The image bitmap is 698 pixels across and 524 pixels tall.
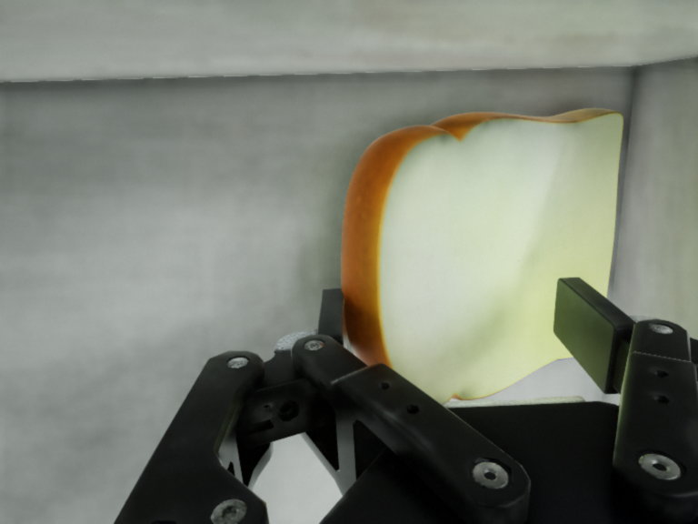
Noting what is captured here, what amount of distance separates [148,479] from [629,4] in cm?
11.9

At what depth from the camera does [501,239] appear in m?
0.17

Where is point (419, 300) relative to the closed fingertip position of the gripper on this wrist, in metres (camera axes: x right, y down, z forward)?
(-0.013, -0.001, -0.022)

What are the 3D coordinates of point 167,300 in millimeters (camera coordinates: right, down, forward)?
(-65, 14, 168)

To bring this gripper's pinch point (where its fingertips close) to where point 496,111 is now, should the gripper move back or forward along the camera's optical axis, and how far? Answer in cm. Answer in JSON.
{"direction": "forward", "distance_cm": 2.1}

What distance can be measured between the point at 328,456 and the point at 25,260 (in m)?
0.12

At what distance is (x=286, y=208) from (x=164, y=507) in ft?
0.38

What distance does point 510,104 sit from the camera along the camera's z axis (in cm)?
19.5

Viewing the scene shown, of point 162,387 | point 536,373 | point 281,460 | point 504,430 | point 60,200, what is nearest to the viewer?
point 504,430

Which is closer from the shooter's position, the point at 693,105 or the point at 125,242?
the point at 125,242

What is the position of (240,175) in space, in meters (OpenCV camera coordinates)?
(-0.038, -0.031, 0.166)

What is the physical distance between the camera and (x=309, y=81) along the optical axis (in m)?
0.17

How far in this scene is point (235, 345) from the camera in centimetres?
18.1

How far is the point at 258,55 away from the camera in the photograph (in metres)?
0.12

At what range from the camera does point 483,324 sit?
0.17m

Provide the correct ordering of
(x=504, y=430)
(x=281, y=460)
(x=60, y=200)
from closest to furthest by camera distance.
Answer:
(x=504, y=430), (x=60, y=200), (x=281, y=460)

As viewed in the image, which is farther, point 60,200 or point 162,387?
point 162,387

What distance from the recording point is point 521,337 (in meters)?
0.18

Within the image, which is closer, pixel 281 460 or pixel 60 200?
pixel 60 200

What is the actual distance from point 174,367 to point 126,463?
42 mm

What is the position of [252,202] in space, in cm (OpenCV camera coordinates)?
(-3.5, -2.1, 17.0)

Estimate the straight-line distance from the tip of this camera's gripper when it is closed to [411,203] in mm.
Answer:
47

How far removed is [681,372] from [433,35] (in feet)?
0.29

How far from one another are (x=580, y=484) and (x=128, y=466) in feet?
0.54

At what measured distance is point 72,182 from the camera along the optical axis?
0.15m

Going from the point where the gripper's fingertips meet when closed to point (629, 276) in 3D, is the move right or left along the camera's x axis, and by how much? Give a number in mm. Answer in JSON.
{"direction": "right", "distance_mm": 102}

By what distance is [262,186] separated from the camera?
17.0cm
